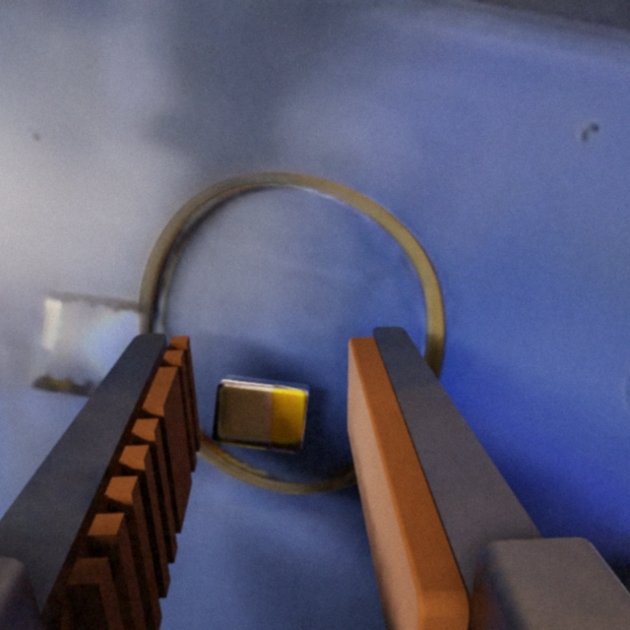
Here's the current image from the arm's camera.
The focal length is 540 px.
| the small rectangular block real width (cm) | 1.3 |
